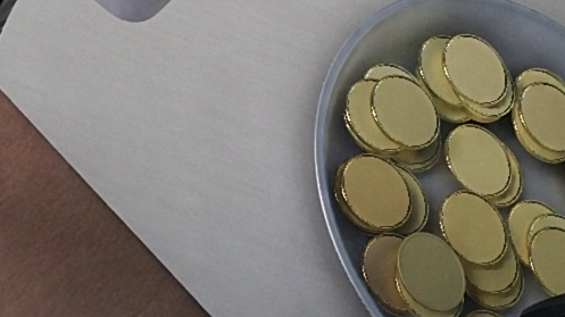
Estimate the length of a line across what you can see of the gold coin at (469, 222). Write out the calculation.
Actual size ≈ 3.4 cm
Edges: (446, 196), (500, 259)
Apparent size = √((500 - 446)² + (259 - 196)²) = 83 px
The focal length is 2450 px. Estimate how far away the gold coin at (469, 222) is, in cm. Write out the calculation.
Distance from the camera = focal length × actual size / apparent size = 2450 × 3.4 / 83 = 100.4 cm
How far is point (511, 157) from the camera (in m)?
1.052
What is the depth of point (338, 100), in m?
1.015
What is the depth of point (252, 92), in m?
1.003
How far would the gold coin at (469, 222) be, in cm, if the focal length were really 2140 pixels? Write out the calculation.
Distance from the camera = focal length × actual size / apparent size = 2140 × 3.4 / 83 = 87.7 cm
